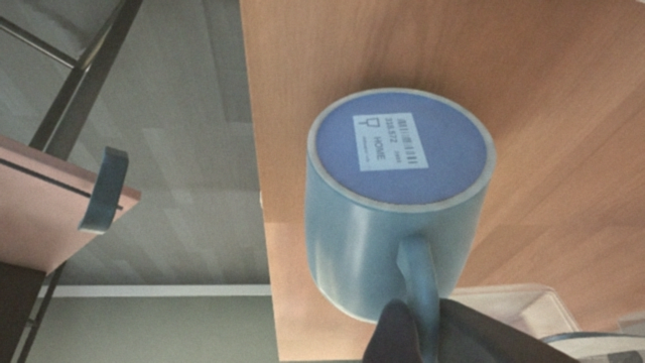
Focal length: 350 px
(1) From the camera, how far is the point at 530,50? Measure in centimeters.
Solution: Around 16.6 cm.
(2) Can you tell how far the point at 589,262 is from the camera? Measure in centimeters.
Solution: Around 38.9 cm.
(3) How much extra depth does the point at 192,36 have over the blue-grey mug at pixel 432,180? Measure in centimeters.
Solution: Around 100.8 cm.
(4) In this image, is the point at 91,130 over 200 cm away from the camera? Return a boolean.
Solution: False
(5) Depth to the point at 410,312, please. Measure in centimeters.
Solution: Around 12.2 cm.
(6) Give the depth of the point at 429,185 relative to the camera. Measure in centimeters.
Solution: Around 12.9 cm.
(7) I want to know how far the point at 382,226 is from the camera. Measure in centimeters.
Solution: Around 12.5 cm.
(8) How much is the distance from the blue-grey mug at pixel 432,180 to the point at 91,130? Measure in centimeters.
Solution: Around 168.3 cm.
